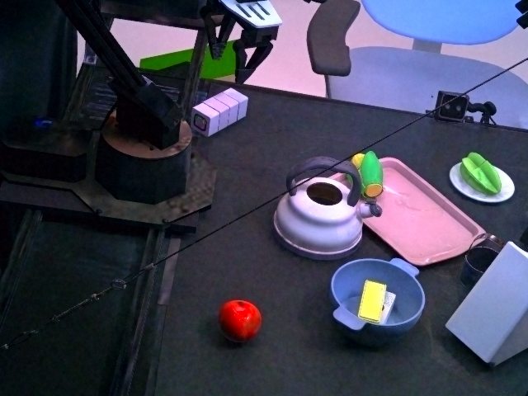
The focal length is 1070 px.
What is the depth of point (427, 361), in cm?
133.3
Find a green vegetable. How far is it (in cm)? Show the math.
Location: (477, 172)
Endpoints: (463, 158), (498, 192)
Span in pixels = √((498 - 463)² + (192 - 158)²) = 49 px
Actual span ≈ 7.5 cm
Distance from the camera = focal length × actual span / span in pixels = 1070 × 7.5 / 49 = 163.8 cm
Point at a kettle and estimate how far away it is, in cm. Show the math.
Location: (331, 211)
Endpoints: (280, 244), (357, 202)
Span in pixels = √((357 - 280)² + (244 - 202)²) = 88 px
Actual span ≈ 12.0 cm
Distance from the camera = focal length × actual span / span in pixels = 1070 × 12.0 / 88 = 145.9 cm
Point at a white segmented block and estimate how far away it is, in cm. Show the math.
Location: (214, 103)
Endpoints: (211, 97), (226, 125)
Span in pixels = √((226 - 211)² + (125 - 97)²) = 32 px
Actual span ≈ 5.0 cm
Distance from the camera = focal length × actual span / span in pixels = 1070 × 5.0 / 32 = 167.2 cm
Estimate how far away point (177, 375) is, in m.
1.26
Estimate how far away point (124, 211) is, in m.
1.43
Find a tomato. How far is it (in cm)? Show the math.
Location: (245, 318)
Endpoints: (217, 321), (261, 321)
Span in pixels = 261 - 217 = 44 px
Actual span ≈ 5.3 cm
Distance from the camera = focal length × actual span / span in pixels = 1070 × 5.3 / 44 = 128.9 cm
